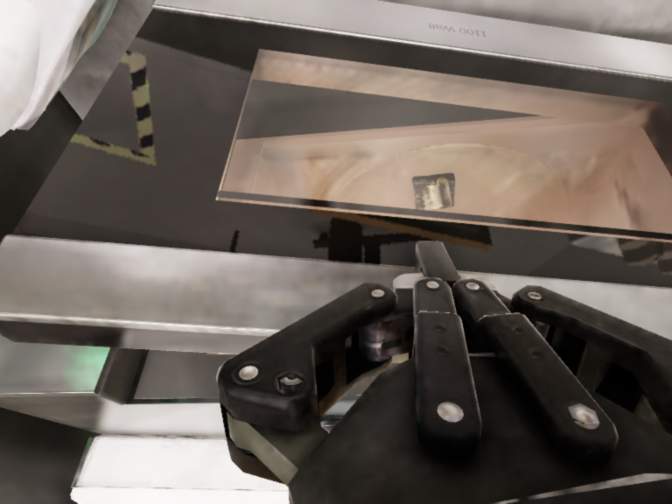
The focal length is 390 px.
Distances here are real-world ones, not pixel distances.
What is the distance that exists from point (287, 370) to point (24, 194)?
0.435 meters

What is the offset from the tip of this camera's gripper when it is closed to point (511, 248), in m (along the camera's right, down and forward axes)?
(0.048, -0.006, 0.021)

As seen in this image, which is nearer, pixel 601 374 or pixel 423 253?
pixel 601 374

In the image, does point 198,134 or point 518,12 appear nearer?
point 198,134

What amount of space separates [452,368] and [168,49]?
0.267m

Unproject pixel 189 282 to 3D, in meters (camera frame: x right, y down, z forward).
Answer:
(-0.060, 0.012, 0.167)

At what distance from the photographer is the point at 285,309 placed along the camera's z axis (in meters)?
0.163

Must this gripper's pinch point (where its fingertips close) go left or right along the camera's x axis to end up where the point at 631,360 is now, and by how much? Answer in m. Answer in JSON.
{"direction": "right", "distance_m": 0.036}

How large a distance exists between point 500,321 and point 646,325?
12.3 cm

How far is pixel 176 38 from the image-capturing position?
0.266 m

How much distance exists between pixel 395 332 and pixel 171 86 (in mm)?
204

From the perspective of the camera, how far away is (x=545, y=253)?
0.192 meters

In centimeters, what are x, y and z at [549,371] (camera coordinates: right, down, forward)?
(4.6, 2.6, 8.3)

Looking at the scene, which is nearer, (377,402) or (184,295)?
(377,402)

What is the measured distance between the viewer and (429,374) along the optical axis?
0.082 m

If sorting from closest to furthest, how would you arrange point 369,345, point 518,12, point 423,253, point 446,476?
point 446,476
point 369,345
point 423,253
point 518,12

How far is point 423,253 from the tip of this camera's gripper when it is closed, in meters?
0.018

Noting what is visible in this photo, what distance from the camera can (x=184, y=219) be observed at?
0.186 meters

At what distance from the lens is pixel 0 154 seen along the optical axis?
380 mm

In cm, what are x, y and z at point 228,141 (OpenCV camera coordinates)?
(-5.7, -6.0, 21.7)

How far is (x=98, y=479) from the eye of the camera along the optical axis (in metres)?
0.339

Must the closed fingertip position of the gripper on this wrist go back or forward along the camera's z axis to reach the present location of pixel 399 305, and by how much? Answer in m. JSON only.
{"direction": "back", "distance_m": 0.046}

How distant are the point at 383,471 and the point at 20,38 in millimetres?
309

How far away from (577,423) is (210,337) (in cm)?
13.5

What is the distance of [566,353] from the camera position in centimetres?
11.9

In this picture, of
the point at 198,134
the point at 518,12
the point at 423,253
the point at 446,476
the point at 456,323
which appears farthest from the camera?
the point at 518,12

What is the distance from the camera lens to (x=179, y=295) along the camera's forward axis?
0.163 metres
